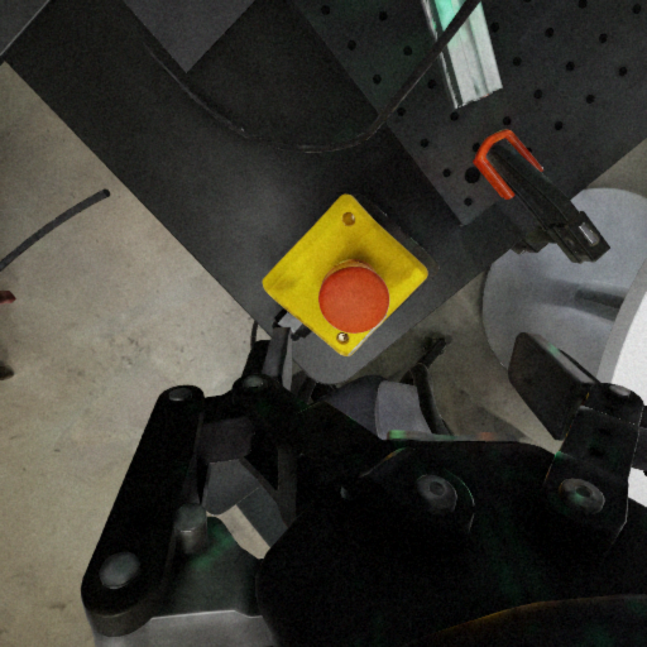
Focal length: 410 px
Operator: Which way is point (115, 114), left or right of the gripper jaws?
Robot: left
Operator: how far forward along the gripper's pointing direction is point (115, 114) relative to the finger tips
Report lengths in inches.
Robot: 6.2
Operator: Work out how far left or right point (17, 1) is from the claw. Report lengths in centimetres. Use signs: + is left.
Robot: 21.9
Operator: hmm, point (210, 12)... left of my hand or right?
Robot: left
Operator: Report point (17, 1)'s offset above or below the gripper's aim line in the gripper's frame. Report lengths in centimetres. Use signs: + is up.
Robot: 15.3
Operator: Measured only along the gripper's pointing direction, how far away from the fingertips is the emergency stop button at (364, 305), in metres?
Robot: 0.044
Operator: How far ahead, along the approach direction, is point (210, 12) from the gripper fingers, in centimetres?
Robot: 16.7
